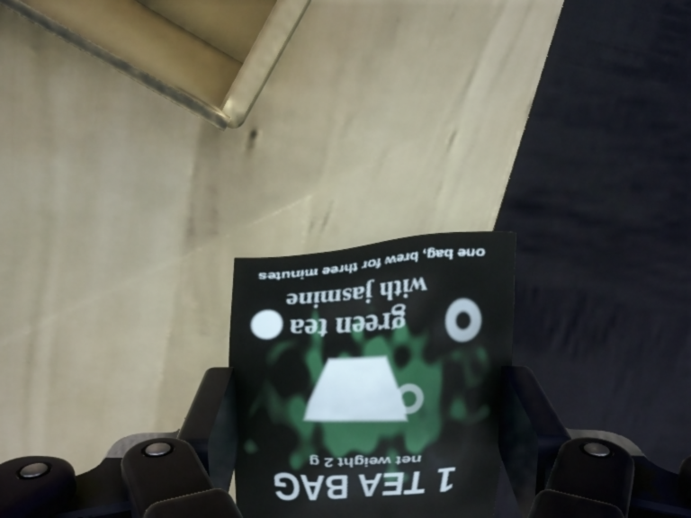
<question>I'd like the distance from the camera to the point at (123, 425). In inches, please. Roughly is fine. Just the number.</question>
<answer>11</answer>
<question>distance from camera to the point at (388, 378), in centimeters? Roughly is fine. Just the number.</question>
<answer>16</answer>
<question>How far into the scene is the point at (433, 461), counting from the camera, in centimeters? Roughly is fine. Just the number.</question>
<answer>17</answer>
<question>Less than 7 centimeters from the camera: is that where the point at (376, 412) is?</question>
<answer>no</answer>
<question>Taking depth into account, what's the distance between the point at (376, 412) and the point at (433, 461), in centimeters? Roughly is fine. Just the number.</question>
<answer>2</answer>
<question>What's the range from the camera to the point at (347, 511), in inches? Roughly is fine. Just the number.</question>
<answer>7</answer>
